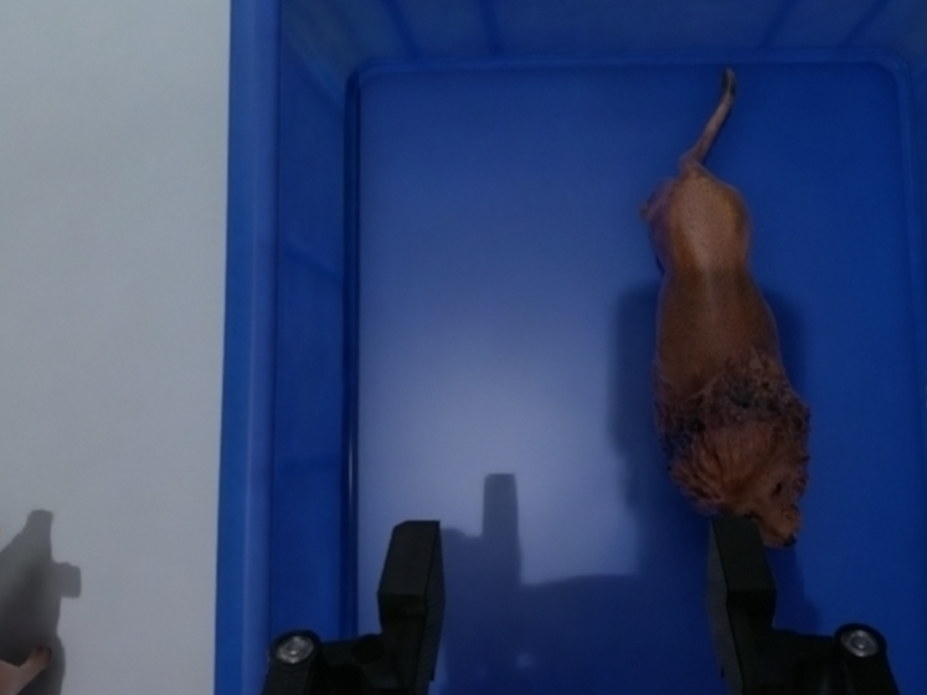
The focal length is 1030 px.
tool tip to the brown animal figurine at <745, 418>, distance please
[A] 1.2in [B] 0.4in [C] 2.0in [D] 0.7in
Answer: C
In the wrist view, how should the gripper be shifted to sit in line with pixel <724, 253>?
[A] 1.4in to the left and 1.1in up [B] 1.4in to the right and 1.1in down [C] 1.4in to the left and 1.1in down [D] 1.4in to the right and 1.1in up
Answer: D
remaining fingertip advance to pixel <724, 253>?
[A] 2.9in [B] 12.1in [C] 5.9in [D] 24.7in
Answer: A
Pixel <592, 233>: nearer than 10in to the end effector's fingertips?
[A] No [B] Yes
Answer: B
